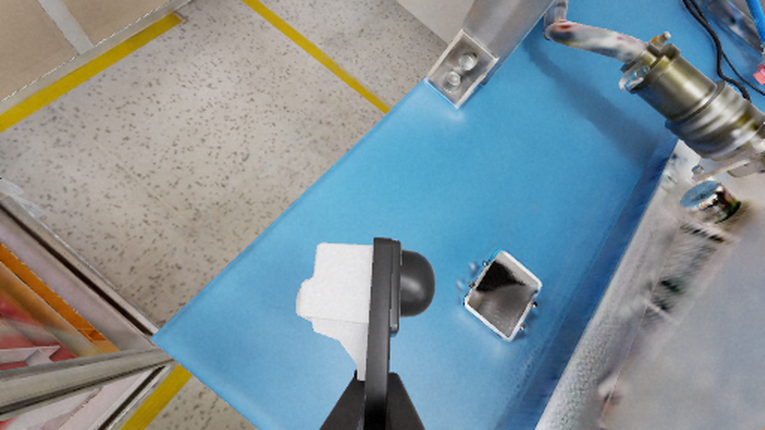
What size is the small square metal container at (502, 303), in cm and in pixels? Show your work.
Physical size ≈ 4.4 cm
Edges: (479, 274), (527, 315)
Size in pixels = sqrt((527 - 479)^2 + (315 - 274)^2) = 63 px
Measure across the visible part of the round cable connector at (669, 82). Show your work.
Physical size ≈ 12.9 cm
Edges: (596, 26), (745, 141)
Size in pixels = sqrt((745 - 596)^2 + (141 - 26)^2) = 188 px
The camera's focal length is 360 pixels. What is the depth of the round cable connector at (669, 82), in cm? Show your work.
Depth = focal length * physical size / size in pixels = 360 * 12.9 / 188 = 24.7 cm
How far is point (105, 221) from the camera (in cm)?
101.7
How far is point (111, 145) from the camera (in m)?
1.080
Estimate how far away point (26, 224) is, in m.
0.845
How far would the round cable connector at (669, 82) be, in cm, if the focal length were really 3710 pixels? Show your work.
Depth = focal length * physical size / size in pixels = 3710 * 12.9 / 188 = 254.6 cm
